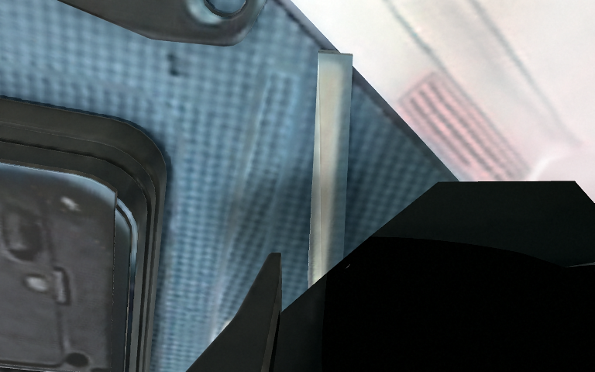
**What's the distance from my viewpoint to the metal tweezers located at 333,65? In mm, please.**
124

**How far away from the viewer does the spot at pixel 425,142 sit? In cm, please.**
13.9

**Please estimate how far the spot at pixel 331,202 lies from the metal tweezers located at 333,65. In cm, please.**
4.2

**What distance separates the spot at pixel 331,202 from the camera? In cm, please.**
14.8

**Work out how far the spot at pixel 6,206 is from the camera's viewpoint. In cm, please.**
11.7

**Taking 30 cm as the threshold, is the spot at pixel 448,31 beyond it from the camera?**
no

